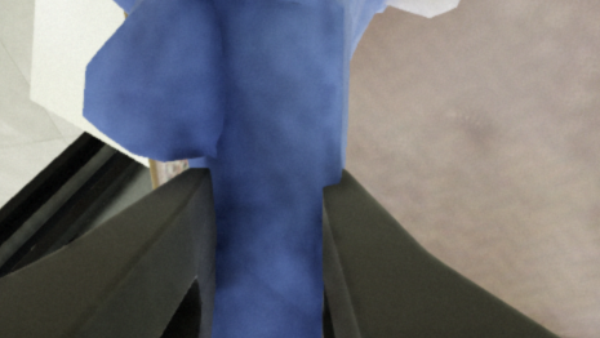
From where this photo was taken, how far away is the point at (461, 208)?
Roughly 353mm from the viewpoint.
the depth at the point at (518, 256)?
357mm.
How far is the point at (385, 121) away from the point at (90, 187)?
Around 527mm, point to point.
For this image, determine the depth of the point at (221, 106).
Roughly 82mm.
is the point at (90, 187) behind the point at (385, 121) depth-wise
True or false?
True.
